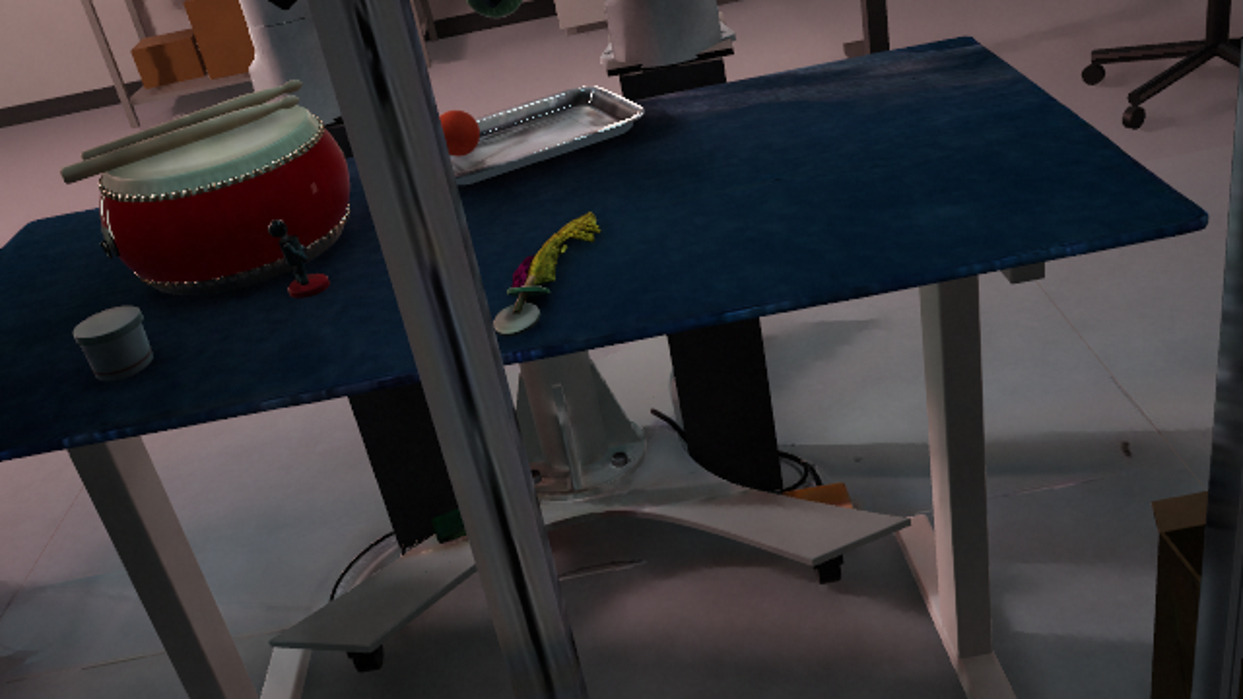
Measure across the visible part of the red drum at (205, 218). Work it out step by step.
True span: about 24.8 cm
Edge pixels: (106, 254), (347, 168)
Span in pixels = sqrt((347 - 106)^2 + (254 - 168)^2) = 256 px
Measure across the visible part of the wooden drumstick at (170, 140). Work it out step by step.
True span: about 23.9 cm
Edge pixels: (62, 176), (299, 98)
Span in pixels = sqrt((299 - 62)^2 + (176 - 98)^2) = 250 px
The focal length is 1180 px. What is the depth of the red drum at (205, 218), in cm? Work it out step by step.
Depth = focal length * true span / span in pixels = 1180 * 24.8 / 256 = 114.3 cm
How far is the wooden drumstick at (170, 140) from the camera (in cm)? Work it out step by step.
Depth = focal length * true span / span in pixels = 1180 * 23.9 / 250 = 112.8 cm
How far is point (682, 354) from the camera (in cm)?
177.8
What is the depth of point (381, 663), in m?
1.714
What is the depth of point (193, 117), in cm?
121.8
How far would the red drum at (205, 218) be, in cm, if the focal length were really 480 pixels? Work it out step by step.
Depth = focal length * true span / span in pixels = 480 * 24.8 / 256 = 46.5 cm
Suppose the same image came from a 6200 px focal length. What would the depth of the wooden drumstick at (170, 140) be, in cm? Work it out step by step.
Depth = focal length * true span / span in pixels = 6200 * 23.9 / 250 = 592.7 cm
